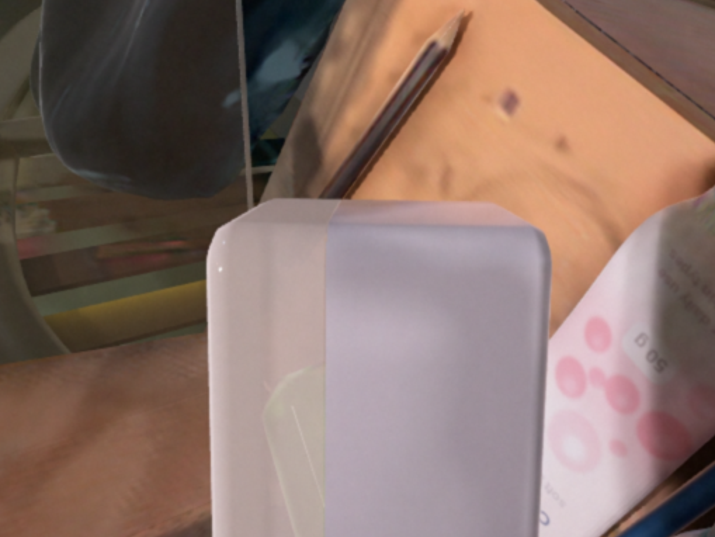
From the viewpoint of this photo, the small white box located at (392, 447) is 82 mm away.
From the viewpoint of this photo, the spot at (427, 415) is 81 mm away.
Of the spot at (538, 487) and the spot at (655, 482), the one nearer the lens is the spot at (538, 487).
